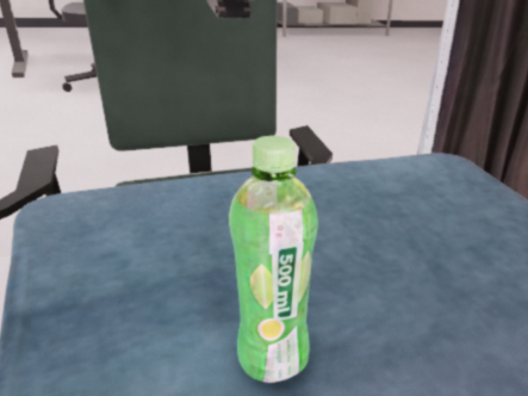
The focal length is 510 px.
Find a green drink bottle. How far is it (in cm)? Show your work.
Position in the image: (271, 307)
Edges: (237, 274), (309, 274)
Apparent size = 309 - 237 = 72 px
True size: about 5.6 cm
Depth = focal length * true size / apparent size = 510 * 5.6 / 72 = 39.7 cm
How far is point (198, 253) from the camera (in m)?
0.611
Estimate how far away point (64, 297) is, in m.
0.526
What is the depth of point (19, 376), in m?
0.437
